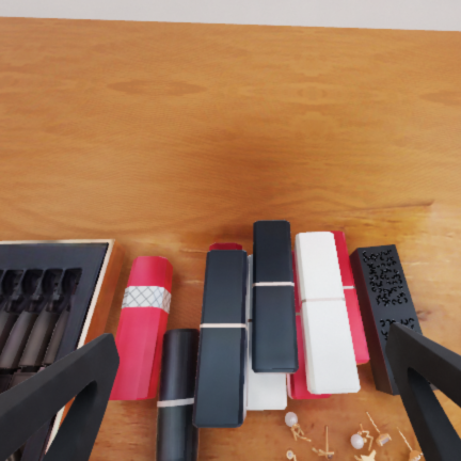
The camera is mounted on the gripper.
- the black square lipstick at (220, 280) width across (cm): 2
- the white square lipstick at (330, 327) overall length (cm): 7
- estimated width of the white square lipstick at (330, 327) (cm): 2
